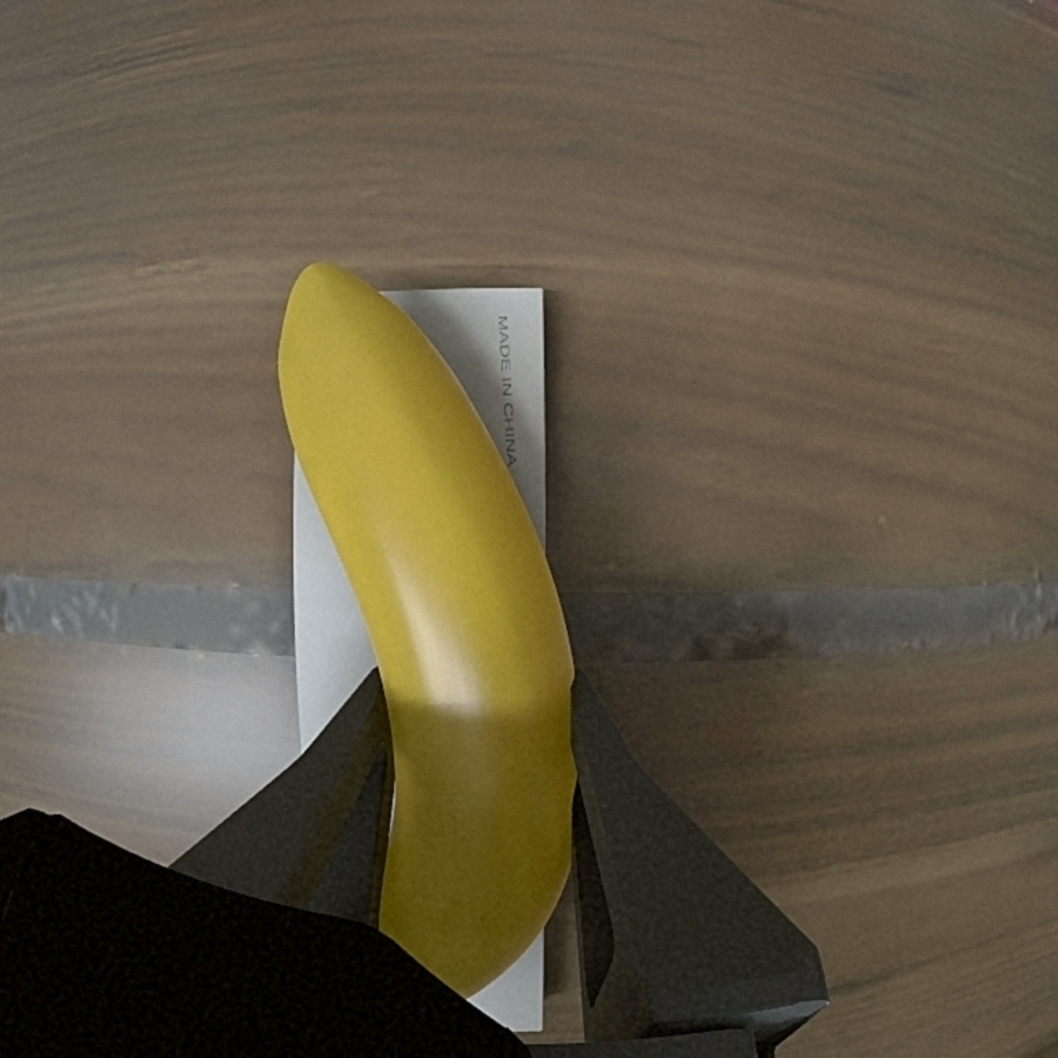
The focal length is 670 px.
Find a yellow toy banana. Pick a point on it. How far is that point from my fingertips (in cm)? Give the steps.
Where the fingertips would meet: pixel (479, 688), depth: about 12.9 cm
Yellow toy banana: pixel (463, 532), depth: about 10.5 cm
Ahead = object depth - fingertip depth = 10.5 - 12.9 = -2.4 cm
Right of the fingertips: about -0.1 cm
Down from the fingertips: about -3.1 cm
Straight-line distance = sqrt(ahead^2 + right^2 + down^2) = sqrt((-2.4)^2 + (-0.1)^2 + (-3.1)^2) = 3.9 cm
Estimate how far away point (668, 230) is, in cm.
16.5
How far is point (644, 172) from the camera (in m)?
0.165
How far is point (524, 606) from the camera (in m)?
0.108
